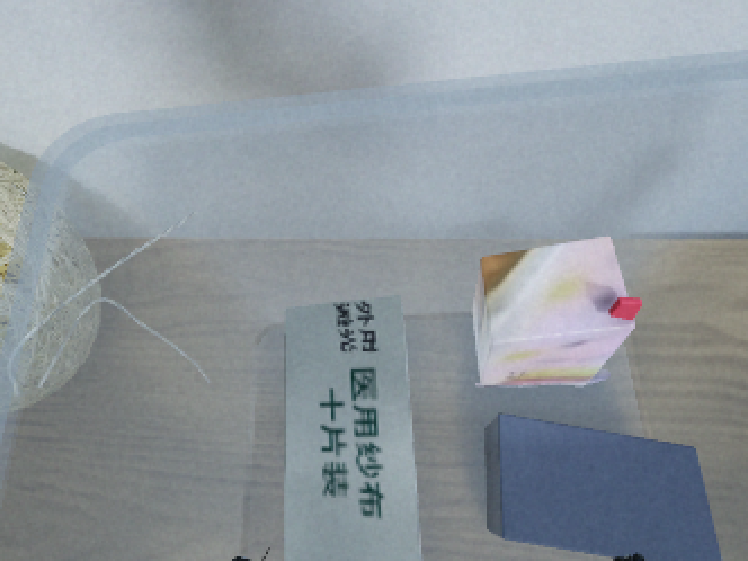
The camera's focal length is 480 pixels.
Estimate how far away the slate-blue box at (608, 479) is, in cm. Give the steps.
True size ≈ 4.6 cm
Opposite edges: (596, 553), (616, 432)
Size in pixels = sqrt((616 - 596)^2 + (553 - 432)^2) = 123 px
Distance = focal length * true size / size in pixels = 480 * 4.6 / 123 = 18.0 cm
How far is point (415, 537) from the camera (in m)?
0.169
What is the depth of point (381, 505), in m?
0.174
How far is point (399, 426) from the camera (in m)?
0.182
